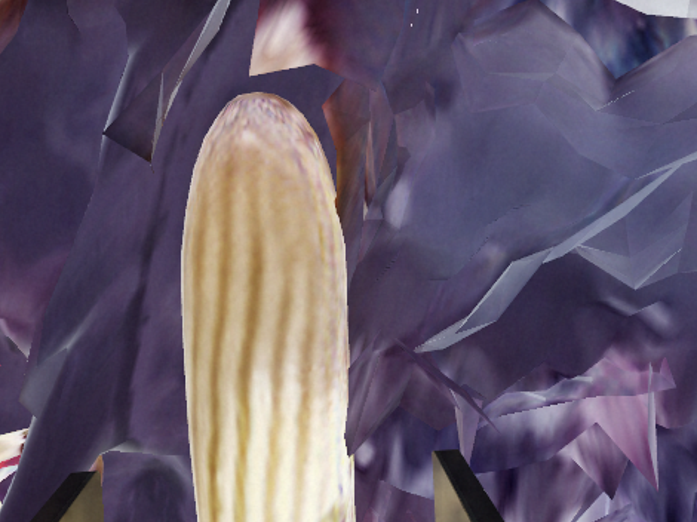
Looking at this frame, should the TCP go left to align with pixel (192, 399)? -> yes
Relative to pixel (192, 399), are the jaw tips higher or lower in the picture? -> The jaw tips are lower in the picture.
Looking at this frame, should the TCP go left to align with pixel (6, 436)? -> yes
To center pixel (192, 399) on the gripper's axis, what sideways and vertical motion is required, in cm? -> Go 2.3 centimetres left and 1.8 centimetres up.
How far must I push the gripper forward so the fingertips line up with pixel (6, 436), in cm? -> Something like 4.3 centimetres.
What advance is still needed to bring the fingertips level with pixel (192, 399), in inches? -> 0.2 inches along the approach axis.
